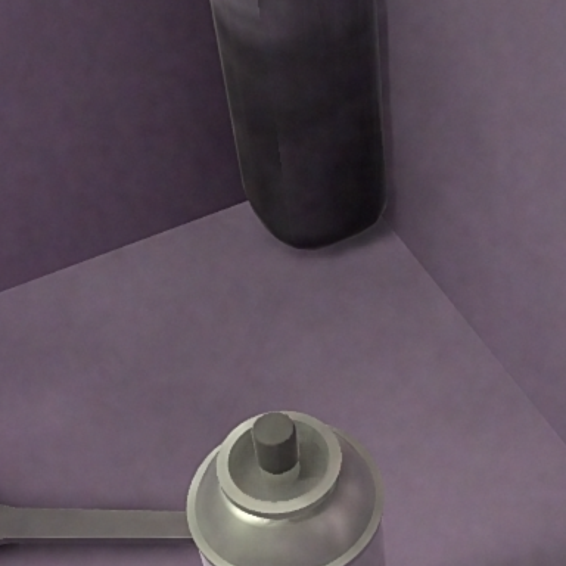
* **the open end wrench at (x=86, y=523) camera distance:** 18.3 inches.
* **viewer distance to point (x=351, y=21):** 18.8 inches.
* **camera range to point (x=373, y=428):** 19.4 inches.
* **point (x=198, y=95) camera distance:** 21.3 inches.
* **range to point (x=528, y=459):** 18.7 inches.
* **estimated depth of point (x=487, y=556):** 17.6 inches.
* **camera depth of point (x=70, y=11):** 19.3 inches.
